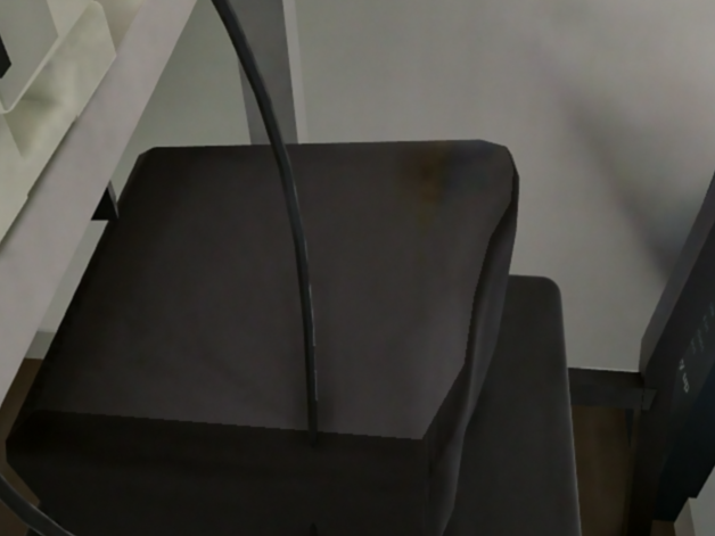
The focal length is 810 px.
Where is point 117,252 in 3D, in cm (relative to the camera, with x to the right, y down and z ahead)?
(-10.7, -0.7, 36.3)

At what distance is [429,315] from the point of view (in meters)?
0.32

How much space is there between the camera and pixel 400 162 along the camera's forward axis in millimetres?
388

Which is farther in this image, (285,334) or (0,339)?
(285,334)

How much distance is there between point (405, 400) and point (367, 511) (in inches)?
1.99

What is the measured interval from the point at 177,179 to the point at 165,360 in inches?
4.37

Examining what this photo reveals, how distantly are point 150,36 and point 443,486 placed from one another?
8.33 inches

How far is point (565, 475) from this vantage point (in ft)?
1.56

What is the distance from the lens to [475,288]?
34.2 centimetres

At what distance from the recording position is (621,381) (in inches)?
25.75

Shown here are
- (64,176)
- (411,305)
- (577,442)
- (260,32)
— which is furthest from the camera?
(577,442)

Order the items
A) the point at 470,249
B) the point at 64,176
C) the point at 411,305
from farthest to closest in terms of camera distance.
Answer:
the point at 470,249 → the point at 411,305 → the point at 64,176

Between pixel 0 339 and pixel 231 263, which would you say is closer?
pixel 0 339

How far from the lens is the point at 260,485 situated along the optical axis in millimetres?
309

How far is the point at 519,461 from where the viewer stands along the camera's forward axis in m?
0.48

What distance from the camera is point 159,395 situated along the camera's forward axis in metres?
0.31

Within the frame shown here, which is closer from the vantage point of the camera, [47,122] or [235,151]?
[47,122]

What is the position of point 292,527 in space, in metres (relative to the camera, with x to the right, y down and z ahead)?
(-0.027, 0.108, 0.336)

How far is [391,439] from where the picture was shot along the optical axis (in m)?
0.29

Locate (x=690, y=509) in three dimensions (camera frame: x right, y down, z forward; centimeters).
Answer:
(34.2, 24.8, 83.2)

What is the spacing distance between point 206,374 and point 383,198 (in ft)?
0.38

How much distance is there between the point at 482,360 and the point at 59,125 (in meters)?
0.29

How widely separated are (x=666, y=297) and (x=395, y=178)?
305mm
